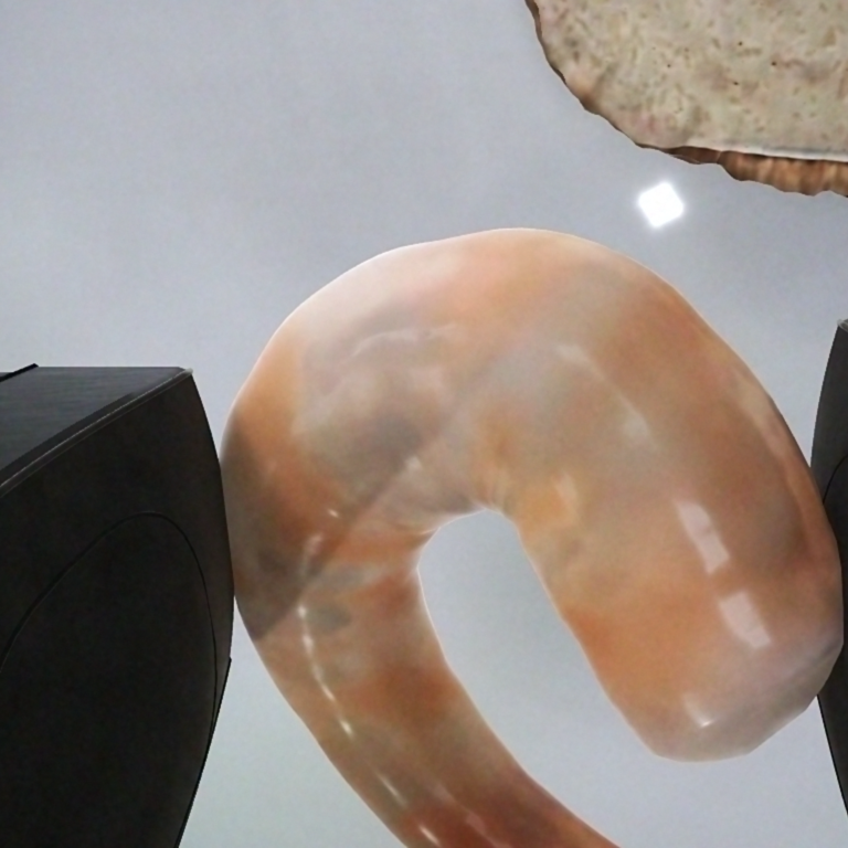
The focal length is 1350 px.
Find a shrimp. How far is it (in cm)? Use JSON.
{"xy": [737, 617], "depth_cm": 6.4}
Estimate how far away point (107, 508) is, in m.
0.06
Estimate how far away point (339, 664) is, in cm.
8.2
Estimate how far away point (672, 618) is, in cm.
6.5
